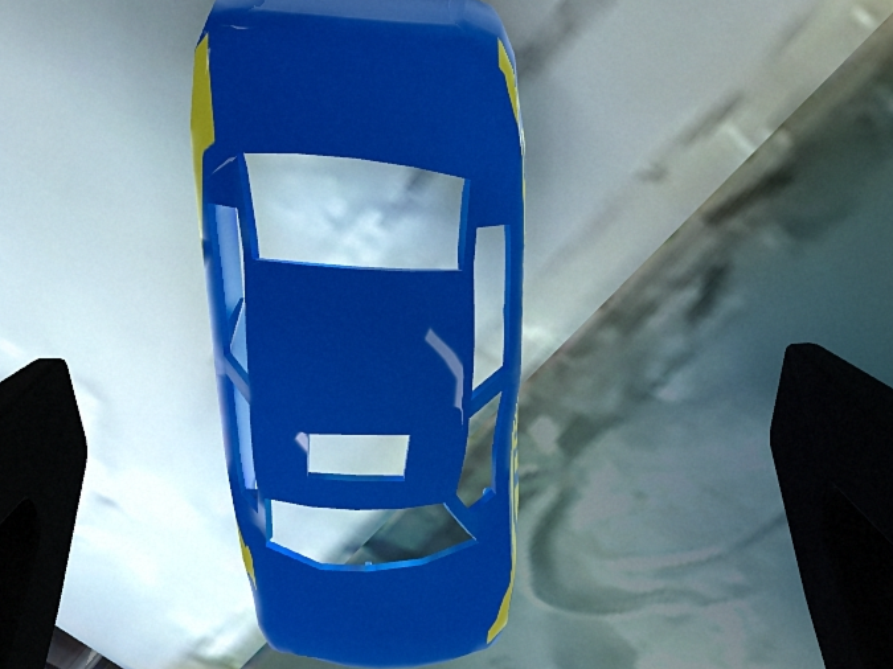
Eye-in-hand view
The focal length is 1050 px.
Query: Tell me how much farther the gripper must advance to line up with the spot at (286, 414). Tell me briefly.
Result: Looking down the gripper's axis, the fingertips are behind the spot at (286, 414) by 2.9 cm.
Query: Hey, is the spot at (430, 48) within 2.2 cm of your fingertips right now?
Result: No
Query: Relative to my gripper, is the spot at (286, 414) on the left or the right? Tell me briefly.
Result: With respect to the fingers, the spot at (286, 414) is located on the left.
